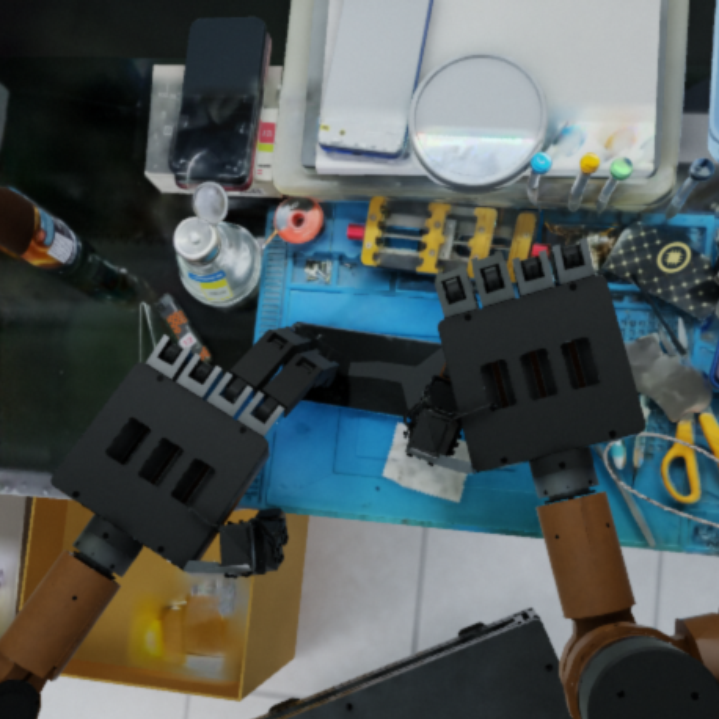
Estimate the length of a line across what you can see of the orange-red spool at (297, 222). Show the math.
True span ~ 5.0 cm
Opposite edges: (273, 222), (326, 222)
Span in the image = 326 - 273 = 53 px
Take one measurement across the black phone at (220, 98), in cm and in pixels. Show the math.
True span ~ 7.4 cm
Opposite edges: (180, 94), (257, 103)
Span in the image = sqrt((257 - 180)**2 + (103 - 94)**2) = 78 px
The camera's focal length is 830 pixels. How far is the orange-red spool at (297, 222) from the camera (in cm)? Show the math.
Distance = focal length * true span / span in the image = 830 * 5.0 / 53 = 78.3 cm
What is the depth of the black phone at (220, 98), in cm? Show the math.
Distance = focal length * true span / span in the image = 830 * 7.4 / 78 = 78.7 cm
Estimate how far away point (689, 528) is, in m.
0.727
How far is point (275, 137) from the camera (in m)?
0.766
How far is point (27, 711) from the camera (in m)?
0.617
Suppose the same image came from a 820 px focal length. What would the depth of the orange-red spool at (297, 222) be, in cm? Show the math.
Distance = focal length * true span / span in the image = 820 * 5.0 / 53 = 77.4 cm
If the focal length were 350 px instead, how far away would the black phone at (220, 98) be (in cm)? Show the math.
Distance = focal length * true span / span in the image = 350 * 7.4 / 78 = 33.2 cm
